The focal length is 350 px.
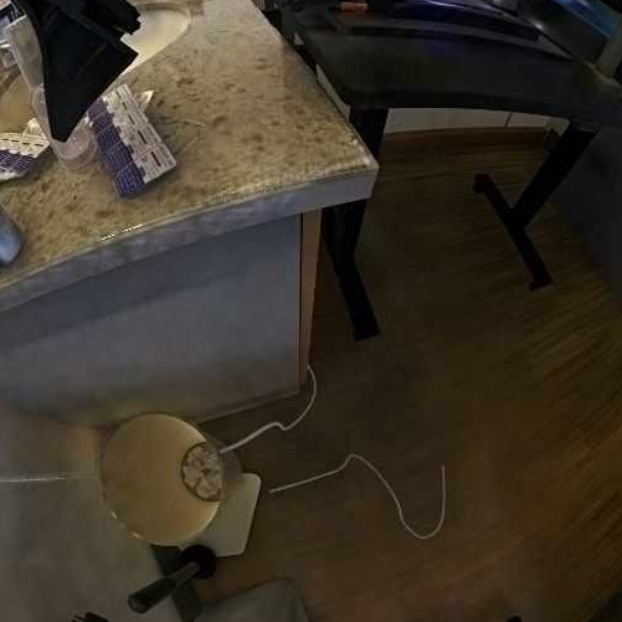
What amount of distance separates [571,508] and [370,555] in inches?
30.24

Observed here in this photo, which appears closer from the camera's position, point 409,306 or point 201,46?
point 201,46

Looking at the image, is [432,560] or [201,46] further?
[432,560]

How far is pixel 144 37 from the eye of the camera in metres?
0.475

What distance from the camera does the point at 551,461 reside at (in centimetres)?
93.5

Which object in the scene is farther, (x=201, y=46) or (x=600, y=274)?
(x=600, y=274)

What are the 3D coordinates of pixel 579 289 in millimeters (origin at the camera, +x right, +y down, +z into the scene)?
(1206, -87, 1225)

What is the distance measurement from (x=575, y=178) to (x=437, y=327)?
3.641 ft

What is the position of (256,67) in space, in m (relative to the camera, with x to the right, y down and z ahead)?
(-0.055, -0.234, 0.273)

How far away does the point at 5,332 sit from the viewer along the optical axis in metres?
0.261

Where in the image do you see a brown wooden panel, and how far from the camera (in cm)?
[312, 255], 35.2 cm

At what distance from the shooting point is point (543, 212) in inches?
55.05

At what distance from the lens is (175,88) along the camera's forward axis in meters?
0.258

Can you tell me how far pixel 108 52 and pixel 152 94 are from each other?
0.357ft

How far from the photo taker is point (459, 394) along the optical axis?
104.0 centimetres

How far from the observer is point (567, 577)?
2.422 ft

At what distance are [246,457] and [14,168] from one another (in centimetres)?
93.1

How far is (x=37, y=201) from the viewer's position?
20.1 cm
